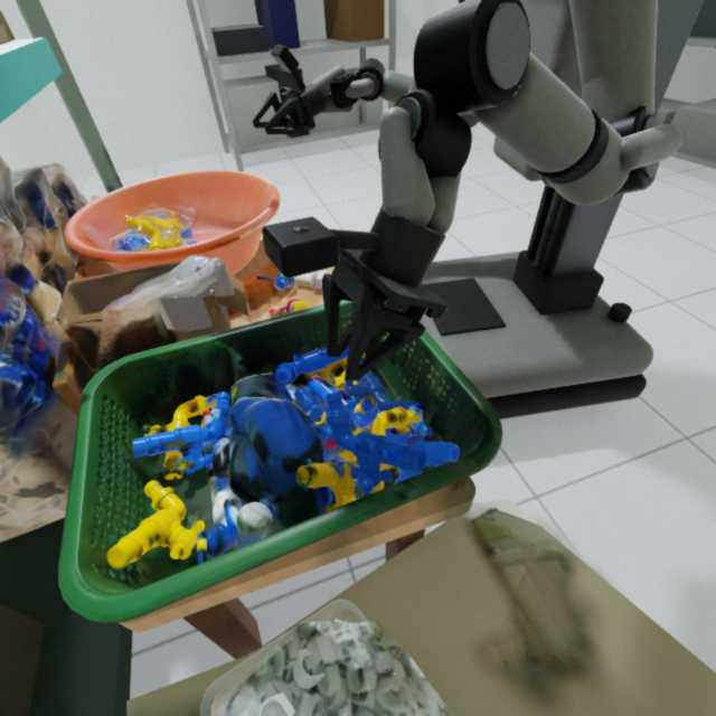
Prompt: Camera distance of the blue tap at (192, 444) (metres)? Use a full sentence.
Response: The distance between the lens and the blue tap at (192, 444) is 0.431 m.

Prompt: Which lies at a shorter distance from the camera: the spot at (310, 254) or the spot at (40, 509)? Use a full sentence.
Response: Between the spot at (40, 509) and the spot at (310, 254), the nearer to the camera turns out to be the spot at (310, 254).

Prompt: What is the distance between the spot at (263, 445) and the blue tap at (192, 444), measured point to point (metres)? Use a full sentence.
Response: The distance from the spot at (263, 445) to the blue tap at (192, 444) is 0.118 m.

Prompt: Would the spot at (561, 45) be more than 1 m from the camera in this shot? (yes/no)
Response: No

